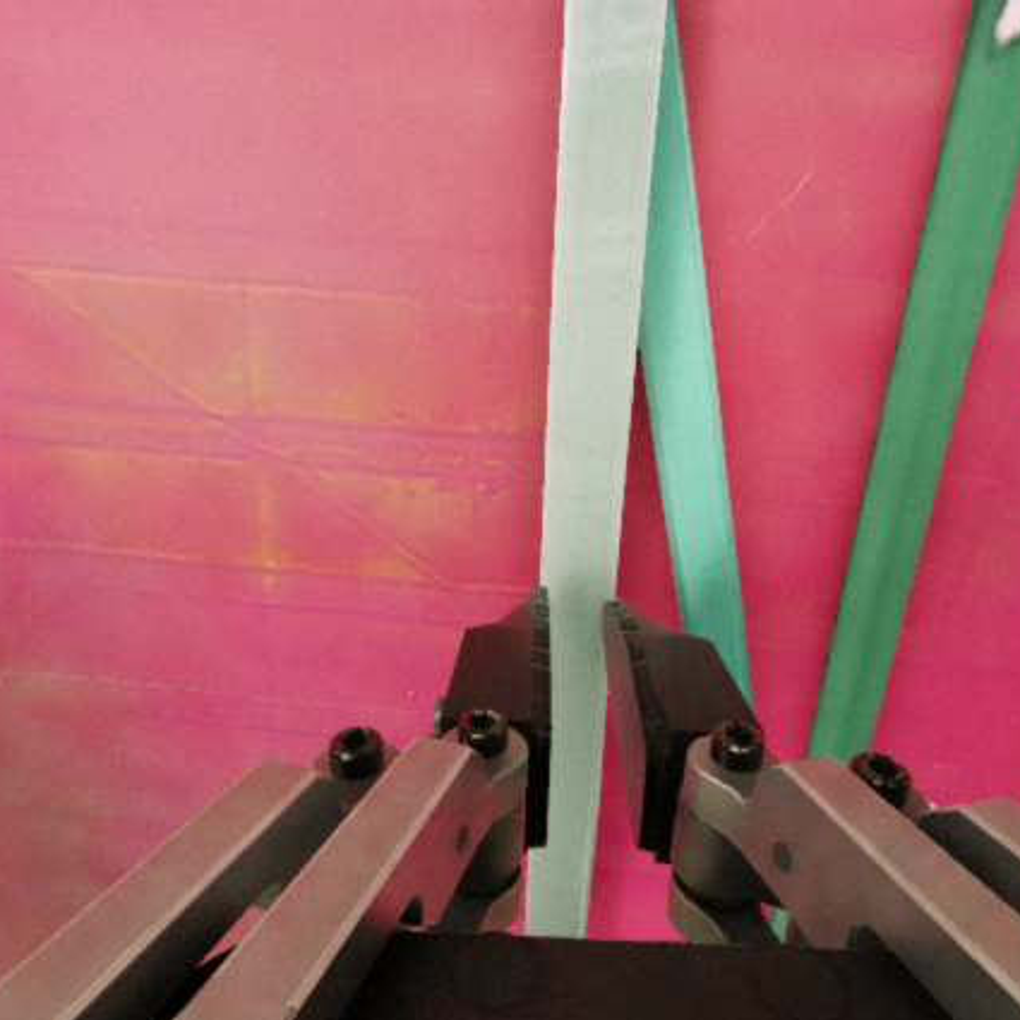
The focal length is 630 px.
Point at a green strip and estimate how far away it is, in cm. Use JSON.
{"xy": [987, 171], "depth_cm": 12.8}
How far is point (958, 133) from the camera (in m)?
0.127
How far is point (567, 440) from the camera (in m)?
0.133
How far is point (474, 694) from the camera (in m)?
0.081
